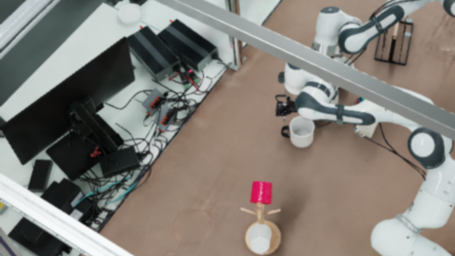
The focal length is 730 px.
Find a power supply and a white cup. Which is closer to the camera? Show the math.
Power supply: pixel (191, 47), depth ≈ 303.2 cm
White cup: pixel (260, 234), depth ≈ 240.8 cm
Comparison: 240.8 < 303.2
Answer: white cup
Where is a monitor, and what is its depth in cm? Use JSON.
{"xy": [59, 111], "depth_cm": 256.2}
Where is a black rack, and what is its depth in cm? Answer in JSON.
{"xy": [391, 52], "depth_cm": 297.4}
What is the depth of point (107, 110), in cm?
292.1
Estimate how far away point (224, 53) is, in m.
3.088
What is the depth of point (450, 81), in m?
2.972
